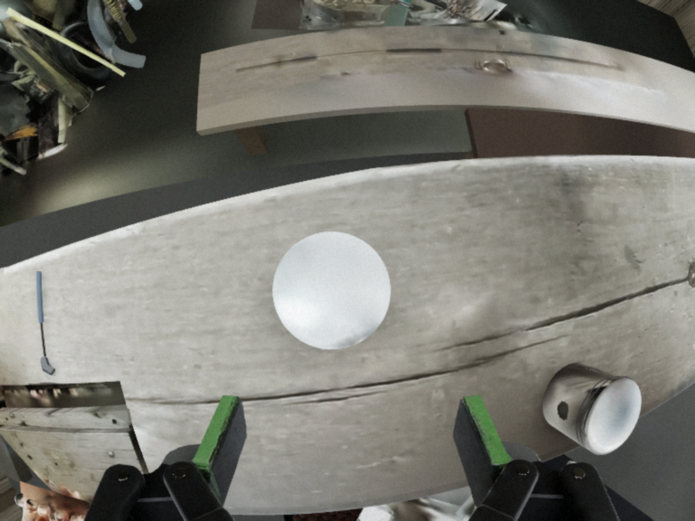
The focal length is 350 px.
Does the camera see the silver piston at pixel <320, 296> at a greater distance than pixel <572, 487>? Answer yes or no.
=> Yes
Does the camera see pixel <591, 482> at a greater distance than pixel <307, 316>? Answer yes or no.
=> No
Does the camera see pixel <297, 301> at a greater distance than pixel <104, 476>? Answer yes or no.
=> Yes
Does the camera see pixel <520, 496> at a greater distance than pixel <337, 289>? Answer yes or no.
=> No
How far is it from pixel <307, 316> over to the silver piston at pixel <320, 296> (centimeters)?
=> Approximately 1.4 centimeters.
